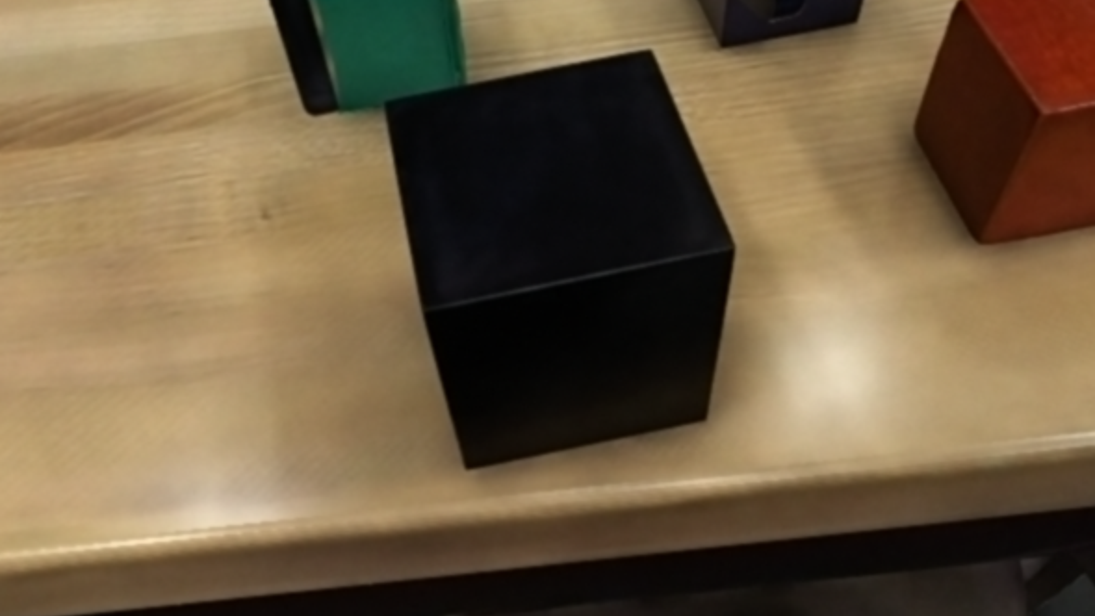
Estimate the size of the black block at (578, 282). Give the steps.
Physical span ~ 9.2 cm
Endpoints: (536, 70), (610, 441)
Span in the image = sqrt((610 - 536)**2 + (441 - 70)**2) = 378 px
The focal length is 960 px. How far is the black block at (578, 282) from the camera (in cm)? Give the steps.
Depth = focal length * physical span / span in the image = 960 * 9.2 / 378 = 23.4 cm
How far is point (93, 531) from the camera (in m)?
0.25
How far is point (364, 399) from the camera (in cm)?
26.6
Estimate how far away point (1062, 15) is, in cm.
25.3
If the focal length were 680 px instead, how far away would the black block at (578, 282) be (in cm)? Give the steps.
Depth = focal length * physical span / span in the image = 680 * 9.2 / 378 = 16.6 cm
